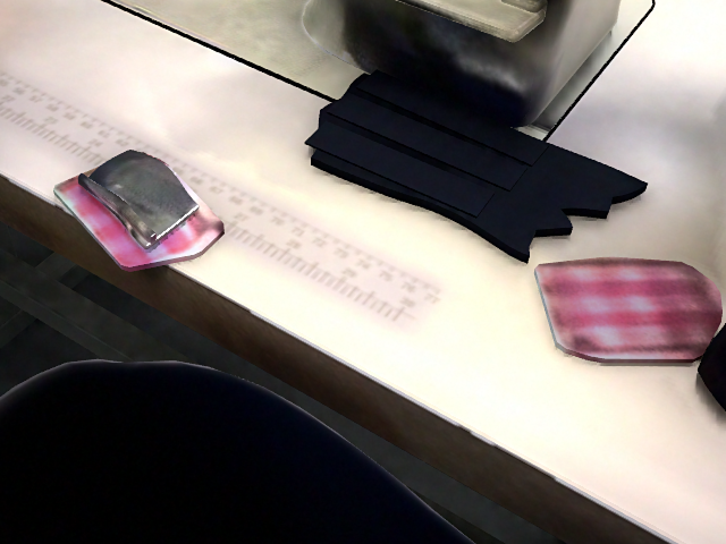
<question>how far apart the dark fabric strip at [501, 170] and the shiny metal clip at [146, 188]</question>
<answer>0.143 metres</answer>
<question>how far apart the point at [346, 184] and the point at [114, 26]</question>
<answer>0.155 metres</answer>
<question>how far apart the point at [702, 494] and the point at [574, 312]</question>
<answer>0.077 metres</answer>
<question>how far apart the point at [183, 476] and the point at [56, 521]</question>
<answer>0.048 metres</answer>
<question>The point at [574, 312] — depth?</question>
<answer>0.337 metres</answer>
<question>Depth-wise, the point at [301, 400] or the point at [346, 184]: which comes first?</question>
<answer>the point at [346, 184]</answer>
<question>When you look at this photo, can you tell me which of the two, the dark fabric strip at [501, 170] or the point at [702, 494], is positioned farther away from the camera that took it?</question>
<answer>the dark fabric strip at [501, 170]</answer>
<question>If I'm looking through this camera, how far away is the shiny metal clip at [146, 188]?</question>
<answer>0.363 metres</answer>
